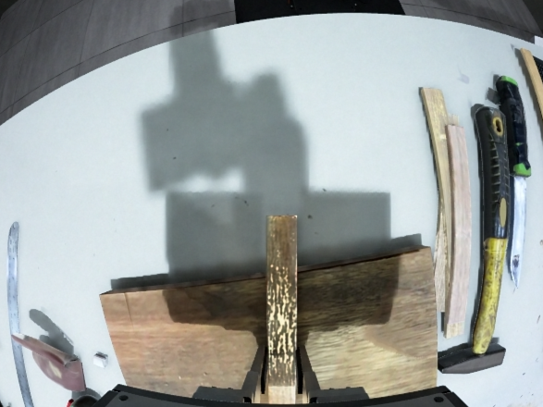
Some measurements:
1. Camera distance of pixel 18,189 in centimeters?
23.8 cm
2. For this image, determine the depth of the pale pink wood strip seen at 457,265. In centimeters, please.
19.2 cm
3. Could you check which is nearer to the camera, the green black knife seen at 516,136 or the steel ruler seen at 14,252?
the green black knife
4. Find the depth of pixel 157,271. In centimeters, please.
22.2 cm
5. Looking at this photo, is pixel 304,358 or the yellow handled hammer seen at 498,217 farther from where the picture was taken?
the yellow handled hammer seen at 498,217
